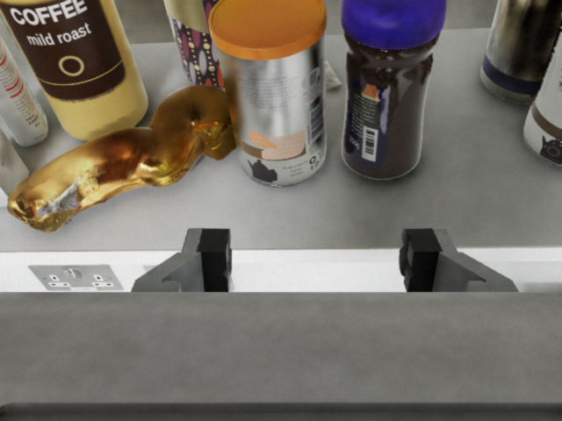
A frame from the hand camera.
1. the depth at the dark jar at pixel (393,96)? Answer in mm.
roughly 356 millimetres
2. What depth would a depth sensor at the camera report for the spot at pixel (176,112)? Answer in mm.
roughly 426 millimetres
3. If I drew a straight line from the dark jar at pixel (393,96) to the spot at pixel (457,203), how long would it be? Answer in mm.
roughly 102 millimetres
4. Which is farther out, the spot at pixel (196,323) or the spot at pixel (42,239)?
the spot at pixel (42,239)
